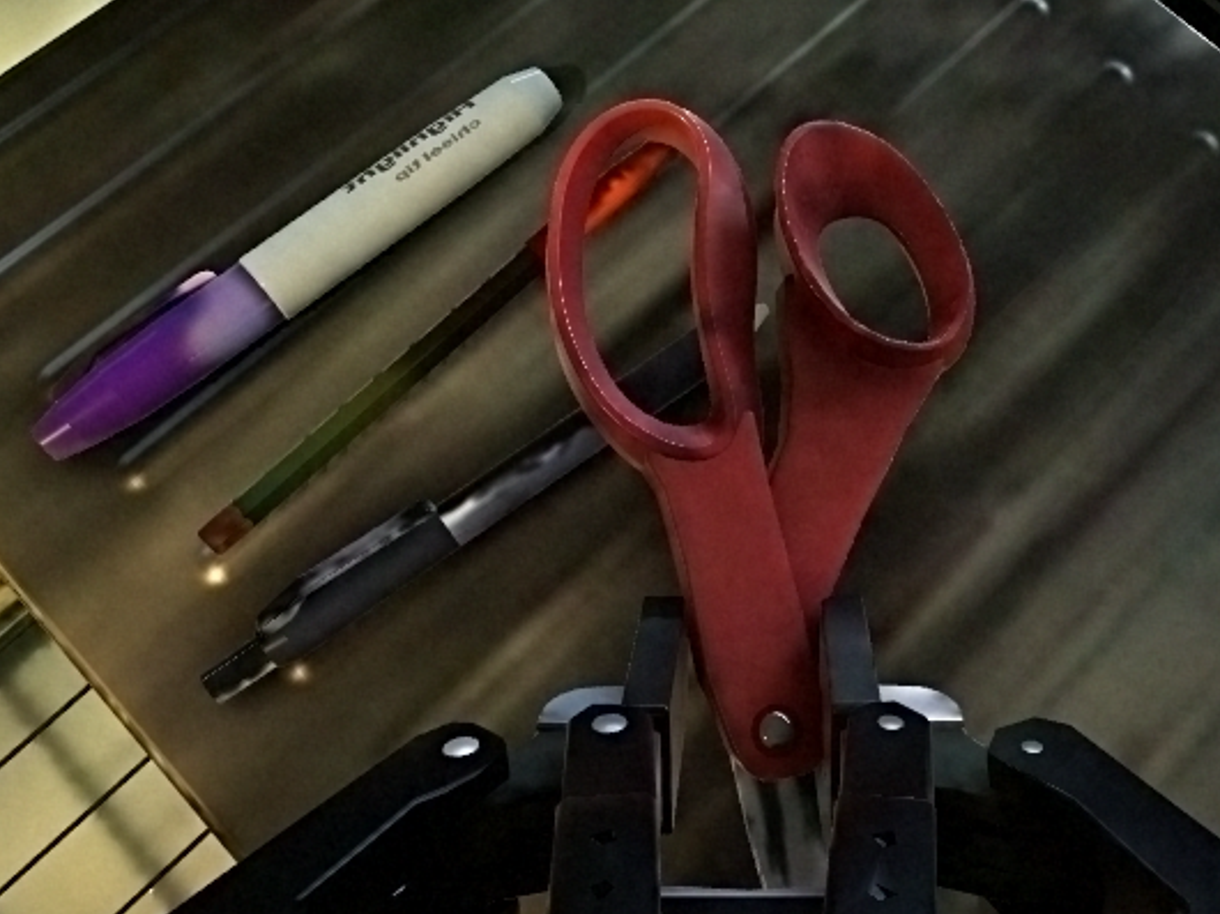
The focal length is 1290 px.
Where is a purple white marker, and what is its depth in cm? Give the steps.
Pixel: (385, 192)
Edge pixels: (262, 290), (554, 85)
Size in the image = √((554 - 262)² + (290 - 85)²) = 357 px
Real size ≈ 8.1 cm
Depth = focal length · real size / size in the image = 1290 · 8.1 / 357 = 29.3 cm
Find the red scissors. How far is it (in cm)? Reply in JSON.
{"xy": [751, 650], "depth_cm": 20.8}
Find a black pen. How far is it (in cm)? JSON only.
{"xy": [553, 454], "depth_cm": 27.7}
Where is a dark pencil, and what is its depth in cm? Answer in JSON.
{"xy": [496, 295], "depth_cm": 29.3}
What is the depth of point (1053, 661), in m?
0.28
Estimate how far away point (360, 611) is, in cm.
26.6
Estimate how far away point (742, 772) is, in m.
0.21
